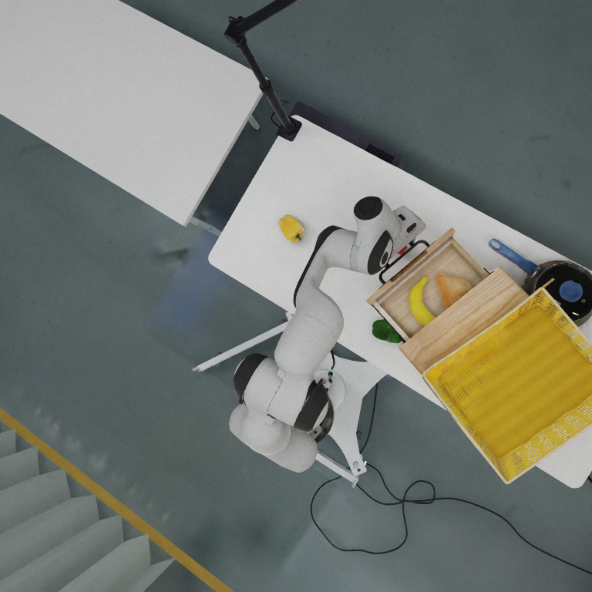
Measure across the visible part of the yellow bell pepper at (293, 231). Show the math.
Actual size ≈ 9.6 cm
Opposite edges: (282, 217), (300, 240)
Size in pixels = √((300 - 282)² + (240 - 217)²) = 29 px
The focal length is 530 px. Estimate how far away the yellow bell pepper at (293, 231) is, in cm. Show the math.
Depth = focal length · actual size / size in pixels = 530 · 9.6 / 29 = 175.4 cm
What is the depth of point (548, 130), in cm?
239.3
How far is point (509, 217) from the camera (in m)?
2.40
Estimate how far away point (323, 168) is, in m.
1.82
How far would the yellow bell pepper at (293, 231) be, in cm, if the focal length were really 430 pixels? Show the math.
Depth = focal length · actual size / size in pixels = 430 · 9.6 / 29 = 142.3 cm
